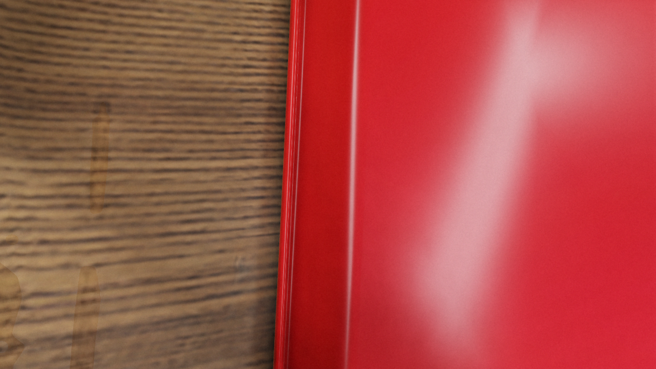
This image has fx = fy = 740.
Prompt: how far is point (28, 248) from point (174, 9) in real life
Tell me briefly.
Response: Just about 0.070 metres.

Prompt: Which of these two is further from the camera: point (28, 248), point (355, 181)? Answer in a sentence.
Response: My answer is point (355, 181).

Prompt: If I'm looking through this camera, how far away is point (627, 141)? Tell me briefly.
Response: Around 0.279 metres.

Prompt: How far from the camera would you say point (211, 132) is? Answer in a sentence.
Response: I'd estimate 0.199 metres.

